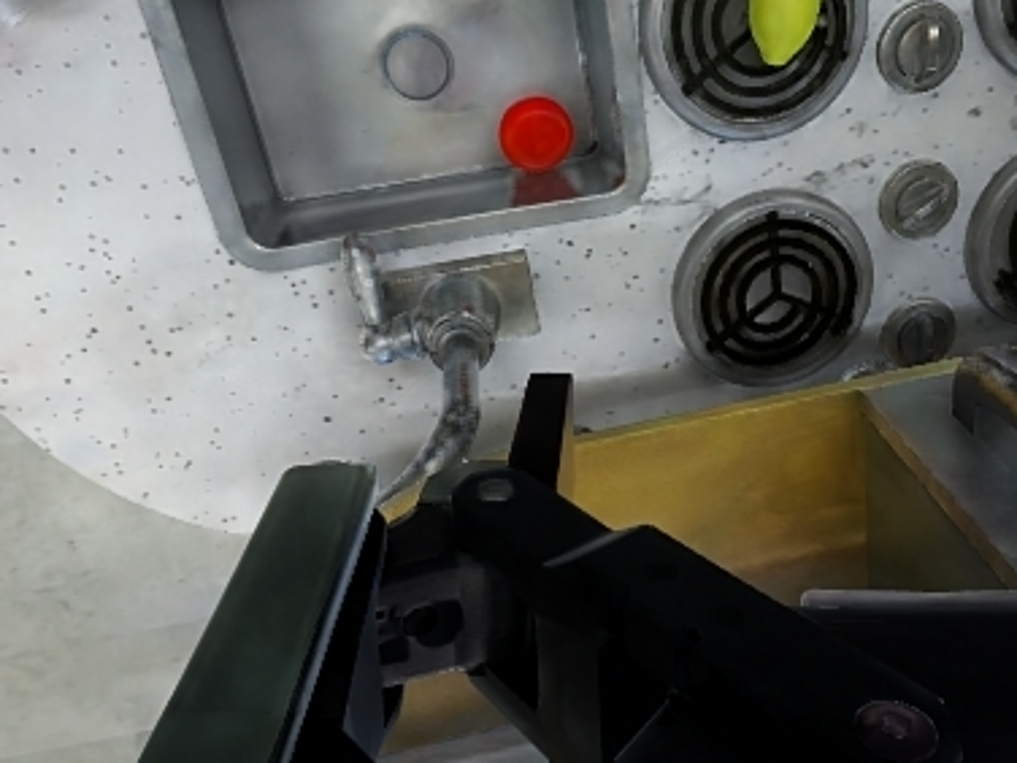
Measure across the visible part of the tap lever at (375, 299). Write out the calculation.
Actual span ≈ 7.5 cm
Endpoints: (359, 233), (391, 362)
Span in the image = √((391 - 359)² + (362 - 233)²) = 133 px
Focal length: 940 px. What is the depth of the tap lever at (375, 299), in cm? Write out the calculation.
Distance from the camera = focal length · actual span / span in the image = 940 · 7.5 / 133 = 53.0 cm
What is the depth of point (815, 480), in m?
0.389
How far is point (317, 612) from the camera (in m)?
0.086
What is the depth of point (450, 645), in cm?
11.7
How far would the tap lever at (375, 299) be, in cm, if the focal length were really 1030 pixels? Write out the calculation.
Distance from the camera = focal length · actual span / span in the image = 1030 · 7.5 / 133 = 58.1 cm
